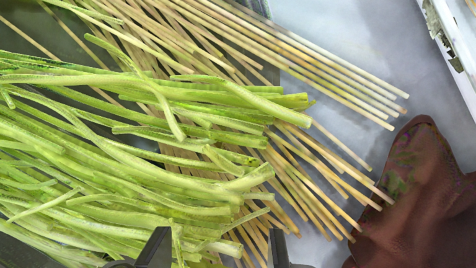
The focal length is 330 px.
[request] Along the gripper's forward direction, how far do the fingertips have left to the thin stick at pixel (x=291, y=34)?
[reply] approximately 8.9 cm
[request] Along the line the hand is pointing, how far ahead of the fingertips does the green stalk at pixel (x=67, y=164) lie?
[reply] approximately 4.8 cm
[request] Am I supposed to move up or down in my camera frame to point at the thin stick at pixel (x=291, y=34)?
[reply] up
